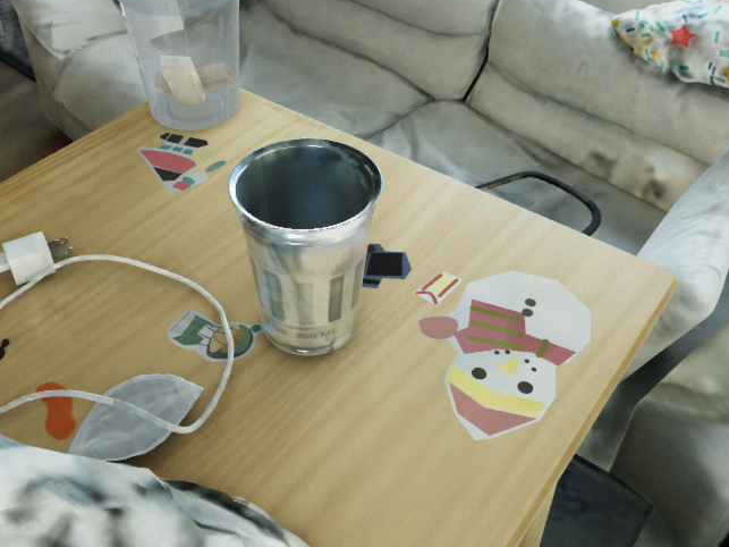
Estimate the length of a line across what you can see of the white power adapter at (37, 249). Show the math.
True size ≈ 2.9 cm
Opposite edges: (32, 234), (45, 271)
Size in pixels = √((45 − 32)² + (271 − 234)²) = 39 px
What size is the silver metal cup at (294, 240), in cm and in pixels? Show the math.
True size ≈ 13.9 cm
Opposite edges: (275, 344), (314, 138)
Size in pixels = √((314 − 275)² + (344 − 138)²) = 210 px
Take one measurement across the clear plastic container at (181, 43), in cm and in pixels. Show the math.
True size ≈ 9.6 cm
Opposite edges: (129, 36), (239, 36)
Size in pixels = 239 − 129 = 110 px
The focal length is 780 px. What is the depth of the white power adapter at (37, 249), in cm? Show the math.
Distance = focal length × true size ÷ size in pixels = 780 × 2.9 ÷ 39 = 58.0 cm
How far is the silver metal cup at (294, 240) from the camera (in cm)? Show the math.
Distance = focal length × true size ÷ size in pixels = 780 × 13.9 ÷ 210 = 51.6 cm
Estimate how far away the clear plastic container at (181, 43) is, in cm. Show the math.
Distance = focal length × true size ÷ size in pixels = 780 × 9.6 ÷ 110 = 68.1 cm
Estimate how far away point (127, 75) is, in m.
2.029
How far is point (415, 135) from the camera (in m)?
1.860
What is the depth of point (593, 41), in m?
1.653
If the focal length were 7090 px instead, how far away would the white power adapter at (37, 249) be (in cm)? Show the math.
Distance = focal length × true size ÷ size in pixels = 7090 × 2.9 ÷ 39 = 527.2 cm
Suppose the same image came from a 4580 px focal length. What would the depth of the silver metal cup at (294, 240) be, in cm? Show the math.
Distance = focal length × true size ÷ size in pixels = 4580 × 13.9 ÷ 210 = 303.2 cm
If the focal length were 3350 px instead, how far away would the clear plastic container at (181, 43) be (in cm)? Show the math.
Distance = focal length × true size ÷ size in pixels = 3350 × 9.6 ÷ 110 = 292.4 cm
